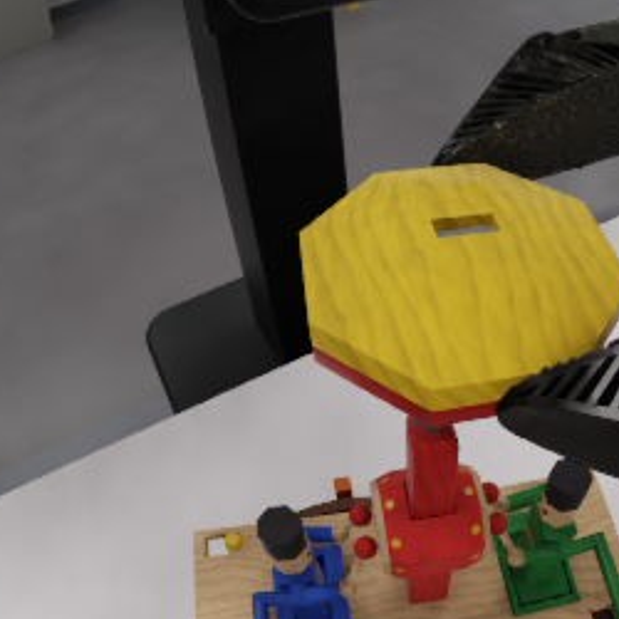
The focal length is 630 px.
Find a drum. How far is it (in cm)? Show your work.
Pixel: (419, 538)
Edges: (376, 528), (487, 510)
Apparent size = sqrt((487 - 376)^2 + (528 - 510)^2) = 112 px
Physical size ≈ 3.5 cm
Distance from the camera = focal length * physical size / apparent size = 630 * 3.5 / 112 = 19.7 cm
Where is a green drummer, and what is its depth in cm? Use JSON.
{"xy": [548, 548], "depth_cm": 21.3}
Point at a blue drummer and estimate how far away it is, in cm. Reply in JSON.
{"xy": [310, 607], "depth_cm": 22.9}
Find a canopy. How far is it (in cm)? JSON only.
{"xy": [489, 298], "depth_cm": 10.5}
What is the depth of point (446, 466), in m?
0.17
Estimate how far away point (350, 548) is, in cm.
26.3
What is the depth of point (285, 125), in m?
0.76
